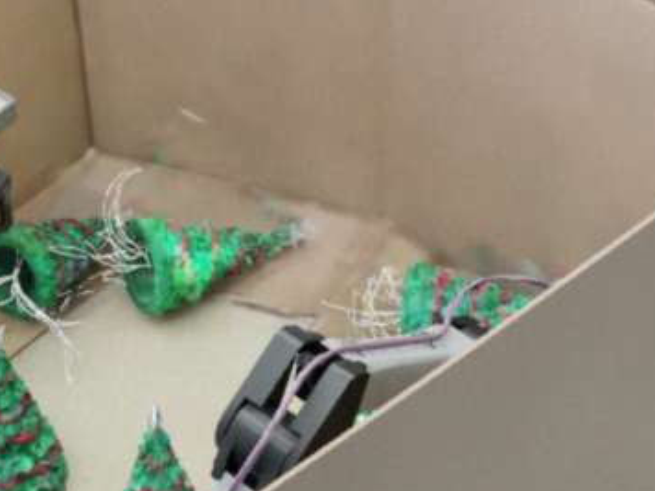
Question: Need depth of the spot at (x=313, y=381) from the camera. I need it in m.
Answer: 2.98 meters, roughly.

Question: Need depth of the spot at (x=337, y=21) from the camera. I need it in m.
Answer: 3.62 meters, roughly.

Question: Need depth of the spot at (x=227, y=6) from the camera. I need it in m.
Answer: 3.66 meters, roughly.

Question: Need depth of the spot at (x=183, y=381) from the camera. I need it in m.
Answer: 3.58 meters, roughly.

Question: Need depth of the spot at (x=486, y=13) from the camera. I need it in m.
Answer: 3.47 meters, roughly.

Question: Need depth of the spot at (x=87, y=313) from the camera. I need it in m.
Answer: 3.67 meters, roughly.

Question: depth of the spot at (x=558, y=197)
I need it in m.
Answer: 3.52 meters, roughly.

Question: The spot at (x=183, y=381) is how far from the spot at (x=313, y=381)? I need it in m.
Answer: That's roughly 0.61 meters.

